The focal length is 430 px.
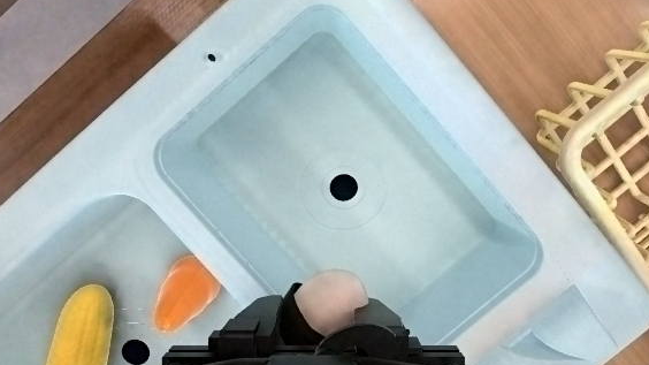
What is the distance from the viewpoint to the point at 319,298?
17.2 centimetres

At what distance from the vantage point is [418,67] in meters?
0.20

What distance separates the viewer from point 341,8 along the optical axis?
194 millimetres

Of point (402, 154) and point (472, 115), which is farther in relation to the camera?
point (402, 154)

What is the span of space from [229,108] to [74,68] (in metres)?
0.13

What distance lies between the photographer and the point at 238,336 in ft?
0.48

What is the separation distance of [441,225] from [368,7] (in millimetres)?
141

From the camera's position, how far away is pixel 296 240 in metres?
0.27

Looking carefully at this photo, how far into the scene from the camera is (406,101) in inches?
8.74

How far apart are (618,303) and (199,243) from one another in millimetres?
212

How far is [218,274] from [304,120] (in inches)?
3.91

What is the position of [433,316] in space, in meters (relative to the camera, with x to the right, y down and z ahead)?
(0.062, 0.074, 0.252)

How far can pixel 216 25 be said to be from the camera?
0.645 feet

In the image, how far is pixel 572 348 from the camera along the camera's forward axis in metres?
0.21

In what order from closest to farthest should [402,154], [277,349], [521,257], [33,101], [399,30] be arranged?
[277,349] → [399,30] → [521,257] → [402,154] → [33,101]

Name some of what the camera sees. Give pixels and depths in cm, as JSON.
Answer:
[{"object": "orange carrot toy", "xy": [185, 299], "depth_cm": 24.0}]

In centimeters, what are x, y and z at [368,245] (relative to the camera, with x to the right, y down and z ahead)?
(2.8, 3.7, 27.3)

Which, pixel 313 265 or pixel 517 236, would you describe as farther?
pixel 313 265
